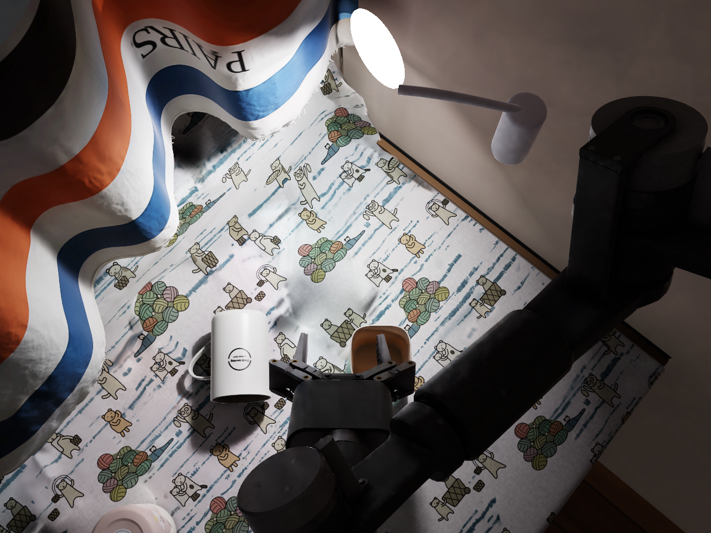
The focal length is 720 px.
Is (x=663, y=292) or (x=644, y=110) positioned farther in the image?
(x=663, y=292)

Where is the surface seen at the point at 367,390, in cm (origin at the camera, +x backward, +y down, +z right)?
(-62.8, 10.9, 1.0)

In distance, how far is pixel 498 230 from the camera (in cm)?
105.8

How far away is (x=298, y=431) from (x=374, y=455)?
116 millimetres

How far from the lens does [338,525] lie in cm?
41.2

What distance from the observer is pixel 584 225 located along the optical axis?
0.50 m

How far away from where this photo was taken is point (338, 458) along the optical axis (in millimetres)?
431

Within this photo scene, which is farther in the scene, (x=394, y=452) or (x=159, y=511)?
(x=159, y=511)

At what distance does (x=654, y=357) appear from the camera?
1.00 meters

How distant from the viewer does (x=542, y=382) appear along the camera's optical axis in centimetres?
48.6

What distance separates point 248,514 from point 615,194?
0.983ft

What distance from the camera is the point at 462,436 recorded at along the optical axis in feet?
1.51

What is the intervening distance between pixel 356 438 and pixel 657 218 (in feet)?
0.91

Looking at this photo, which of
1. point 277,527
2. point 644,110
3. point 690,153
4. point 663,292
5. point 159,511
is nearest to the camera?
point 277,527

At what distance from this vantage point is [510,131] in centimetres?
74.7

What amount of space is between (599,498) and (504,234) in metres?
0.91

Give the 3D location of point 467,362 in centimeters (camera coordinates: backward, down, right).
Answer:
(-48.1, 6.5, 7.6)
